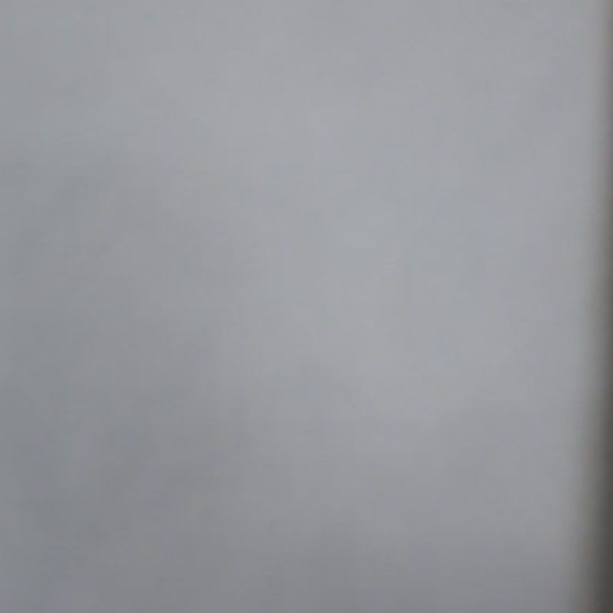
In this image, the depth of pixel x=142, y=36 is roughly 11 centimeters.
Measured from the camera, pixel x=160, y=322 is 10 centimeters away.
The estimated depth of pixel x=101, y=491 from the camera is 9 centimeters.
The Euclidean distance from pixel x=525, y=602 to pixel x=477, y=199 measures 4 centimeters.
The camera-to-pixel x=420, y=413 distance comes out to 9 centimeters.
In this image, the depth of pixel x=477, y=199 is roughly 11 centimeters.
